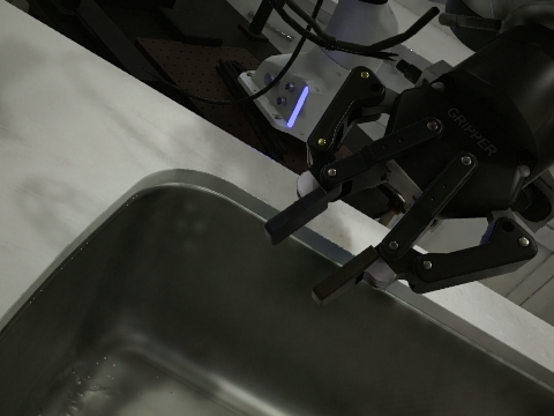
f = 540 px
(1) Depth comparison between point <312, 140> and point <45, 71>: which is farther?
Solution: Point <45, 71>
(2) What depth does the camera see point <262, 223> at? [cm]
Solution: About 58 cm
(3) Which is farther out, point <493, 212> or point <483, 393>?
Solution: Point <483, 393>
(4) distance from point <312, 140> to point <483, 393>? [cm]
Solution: About 48 cm
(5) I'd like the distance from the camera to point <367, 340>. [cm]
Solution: About 62 cm
